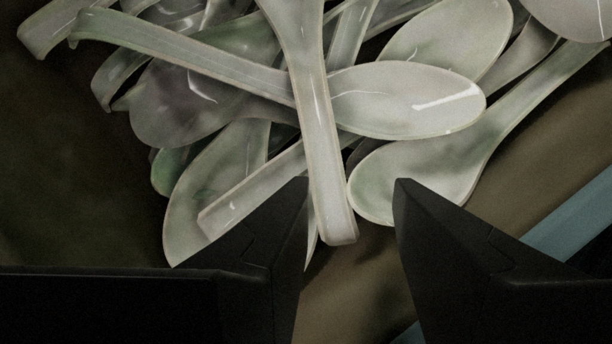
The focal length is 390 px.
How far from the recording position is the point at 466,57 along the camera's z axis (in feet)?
0.572

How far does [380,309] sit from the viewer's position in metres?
0.128

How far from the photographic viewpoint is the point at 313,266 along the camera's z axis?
7.35 inches

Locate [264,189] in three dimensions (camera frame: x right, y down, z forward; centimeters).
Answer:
(-1.8, 0.8, 16.8)

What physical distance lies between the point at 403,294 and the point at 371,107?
82mm

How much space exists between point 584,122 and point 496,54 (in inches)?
1.68

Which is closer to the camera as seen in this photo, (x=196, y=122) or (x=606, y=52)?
(x=196, y=122)

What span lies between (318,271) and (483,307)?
0.122 metres

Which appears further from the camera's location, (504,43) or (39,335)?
(504,43)

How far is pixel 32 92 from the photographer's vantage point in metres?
0.163

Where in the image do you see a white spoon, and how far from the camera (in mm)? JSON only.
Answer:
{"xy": [293, 18], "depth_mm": 167}

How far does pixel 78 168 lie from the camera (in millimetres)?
157

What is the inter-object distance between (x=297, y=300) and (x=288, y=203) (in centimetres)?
2.4

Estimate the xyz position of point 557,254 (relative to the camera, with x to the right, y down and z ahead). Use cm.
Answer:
(7.4, 2.4, 11.5)

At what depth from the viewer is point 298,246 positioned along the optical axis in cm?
8.6

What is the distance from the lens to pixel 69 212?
0.454 feet

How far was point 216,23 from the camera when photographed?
18.8 centimetres
